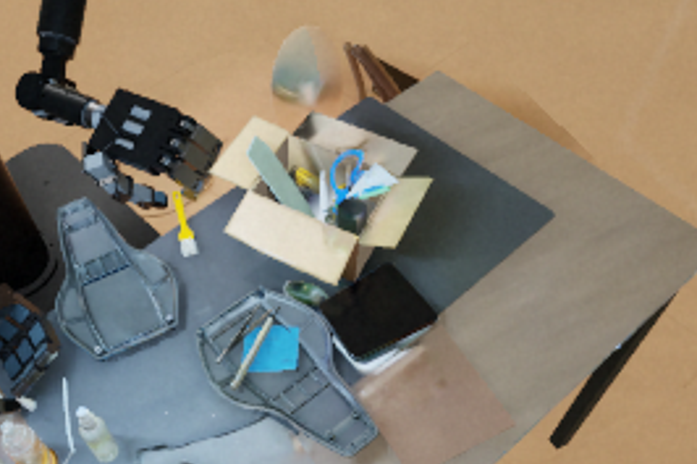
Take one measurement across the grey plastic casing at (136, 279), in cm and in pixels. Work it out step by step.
Real size ≈ 17.4 cm
Edge pixels: (66, 279), (175, 279)
Apparent size = 175 - 66 = 109 px
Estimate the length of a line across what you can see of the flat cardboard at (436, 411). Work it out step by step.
Real size ≈ 15.9 cm
Edge pixels: (398, 353), (463, 451)
Apparent size = √((463 - 398)² + (451 - 353)²) = 118 px
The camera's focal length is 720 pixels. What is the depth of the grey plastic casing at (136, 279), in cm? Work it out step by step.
Depth = focal length × real size / apparent size = 720 × 17.4 / 109 = 114.9 cm
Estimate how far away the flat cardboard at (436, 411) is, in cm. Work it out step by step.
Depth = focal length × real size / apparent size = 720 × 15.9 / 118 = 97.0 cm
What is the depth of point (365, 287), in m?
1.057
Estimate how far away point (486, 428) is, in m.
0.946
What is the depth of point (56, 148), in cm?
177.3
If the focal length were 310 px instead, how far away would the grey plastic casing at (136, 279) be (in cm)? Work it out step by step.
Depth = focal length × real size / apparent size = 310 × 17.4 / 109 = 49.5 cm
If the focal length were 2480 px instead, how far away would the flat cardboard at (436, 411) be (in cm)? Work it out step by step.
Depth = focal length × real size / apparent size = 2480 × 15.9 / 118 = 334.2 cm
